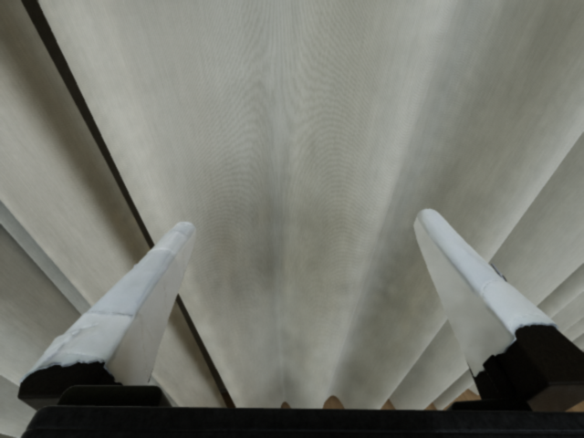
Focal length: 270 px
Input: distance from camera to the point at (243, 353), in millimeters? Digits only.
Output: 512
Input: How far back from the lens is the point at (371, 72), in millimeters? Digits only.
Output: 199
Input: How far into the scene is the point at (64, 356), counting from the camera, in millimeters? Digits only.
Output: 61
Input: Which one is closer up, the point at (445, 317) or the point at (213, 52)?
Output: point at (213, 52)
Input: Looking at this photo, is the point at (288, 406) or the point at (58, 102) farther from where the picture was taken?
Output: point at (288, 406)
